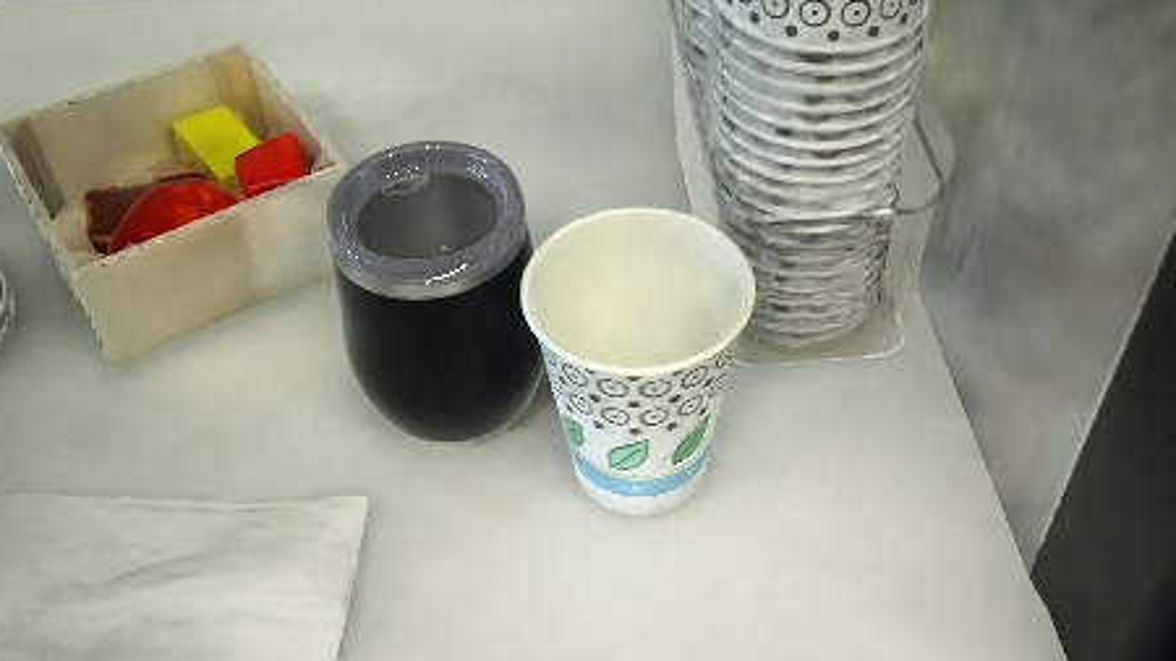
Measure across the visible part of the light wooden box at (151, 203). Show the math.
Real span ≈ 13.4 cm
Endpoints: (49, 249), (318, 129)
Span in the image = √((318 − 49)² + (249 − 129)²) = 295 px
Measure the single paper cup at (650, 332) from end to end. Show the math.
Real span ≈ 12.5 cm
Endpoints: (610, 209), (700, 482)
Span in the image = √((700 − 610)² + (482 − 209)²) = 287 px
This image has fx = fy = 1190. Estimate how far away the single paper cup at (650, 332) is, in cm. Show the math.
Distance from the camera = focal length × real span ÷ span in the image = 1190 × 12.5 ÷ 287 = 51.8 cm
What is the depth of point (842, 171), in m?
0.505
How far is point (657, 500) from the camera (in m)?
0.508
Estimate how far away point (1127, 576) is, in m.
0.413
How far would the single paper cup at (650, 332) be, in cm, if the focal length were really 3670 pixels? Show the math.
Distance from the camera = focal length × real span ÷ span in the image = 3670 × 12.5 ÷ 287 = 159.8 cm
